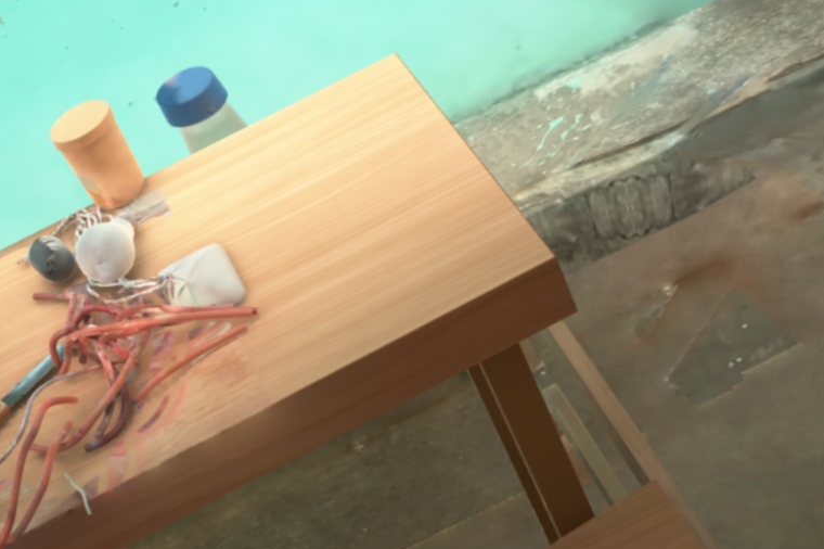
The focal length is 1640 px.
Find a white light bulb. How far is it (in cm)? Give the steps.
Location: (101, 262)
Edge pixels: (76, 247), (134, 247)
Span in the image = 134 - 76 = 58 px
Physical span ~ 5.8 cm
Depth = focal length * physical span / span in the image = 1640 * 5.8 / 58 = 164.0 cm
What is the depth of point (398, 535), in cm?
228.0
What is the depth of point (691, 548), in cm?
154.1
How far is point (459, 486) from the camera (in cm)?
230.3
